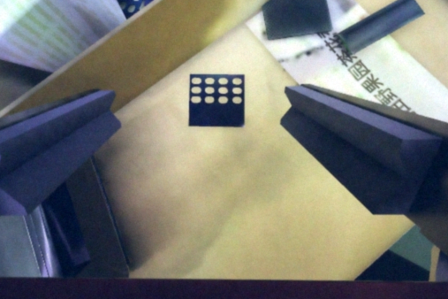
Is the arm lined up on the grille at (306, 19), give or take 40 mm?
No.
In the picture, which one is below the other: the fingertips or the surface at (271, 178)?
The surface at (271, 178).
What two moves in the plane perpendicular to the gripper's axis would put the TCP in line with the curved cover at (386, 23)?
Right: 152 mm, then up: 47 mm.
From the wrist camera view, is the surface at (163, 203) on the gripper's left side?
Yes.
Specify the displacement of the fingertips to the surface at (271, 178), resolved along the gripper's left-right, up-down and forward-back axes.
Right: 59 mm, then down: 70 mm, then forward: 24 mm.
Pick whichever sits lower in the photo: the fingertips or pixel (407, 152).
Pixel (407, 152).
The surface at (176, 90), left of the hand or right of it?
Left.
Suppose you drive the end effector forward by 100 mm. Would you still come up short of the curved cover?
No.
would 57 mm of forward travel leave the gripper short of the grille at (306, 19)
Yes.
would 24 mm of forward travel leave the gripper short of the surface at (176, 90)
Yes.
